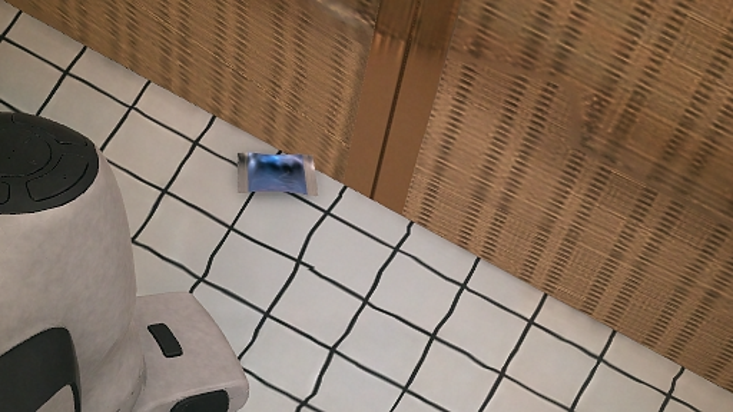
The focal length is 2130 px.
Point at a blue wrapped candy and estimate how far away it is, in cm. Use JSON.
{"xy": [262, 166], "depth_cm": 131.7}
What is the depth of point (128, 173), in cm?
131.9
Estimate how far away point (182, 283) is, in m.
1.297
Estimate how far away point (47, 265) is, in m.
0.824
